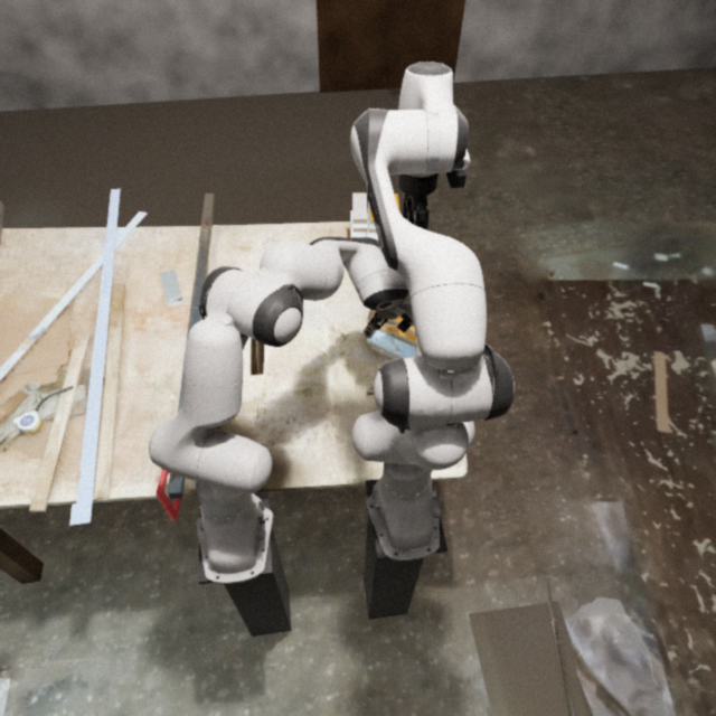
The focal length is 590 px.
Question: Which one's further back, the long pale blue strip near column 90, row 462 or pixel column 181, row 433?
Answer: The long pale blue strip near column 90, row 462.

Question: What distance separates the light wood strip near column 69, row 380 from the camera? No need to be exact.
Answer: ~1.7 metres.

Question: Guess how far pixel column 63, row 359 is from the lens. No need to be exact.
Answer: ~1.8 metres.

Question: What is the direct line distance between the long whitish strip near column 9, row 365 and the light wood strip near column 69, row 380? No need to be exact.
Answer: ~0.2 metres.

Question: what depth is the long whitish strip near column 9, row 365 at
No need to be exact.
Answer: ~1.7 metres.

Question: Does the camera see pixel column 294, row 314 at a greater distance than pixel column 30, row 406? (Y/N)
Answer: N.

Question: Please tell me the depth of pixel column 433, row 544 as seen from the camera. No need to be exact.
Answer: ~1.4 metres.

Question: Depth estimate for pixel column 616, row 614, please. No need to be exact.
Answer: ~2.2 metres.

